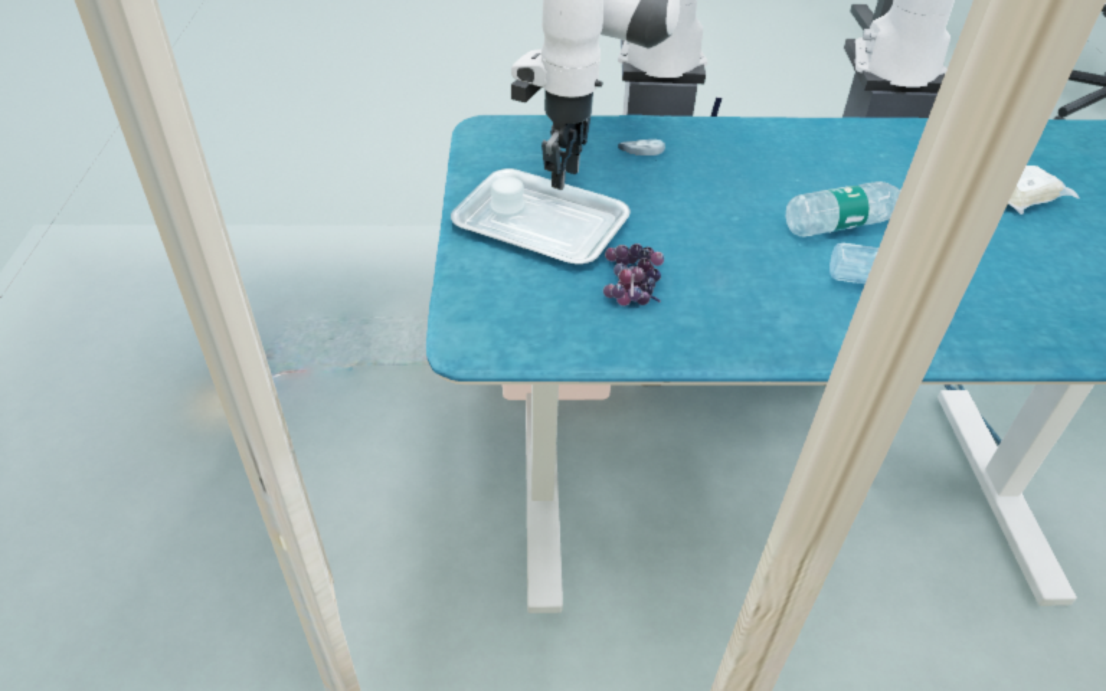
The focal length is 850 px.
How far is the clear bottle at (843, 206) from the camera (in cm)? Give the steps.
Physical span ≈ 6.7 cm
Edges: (840, 187), (847, 228)
Span in pixels = √((847 - 840)² + (228 - 187)²) = 42 px
Distance = focal length × physical span / span in pixels = 850 × 6.7 / 42 = 135.6 cm
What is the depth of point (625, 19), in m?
1.232
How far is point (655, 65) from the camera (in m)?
1.722
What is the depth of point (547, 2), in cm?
118.4
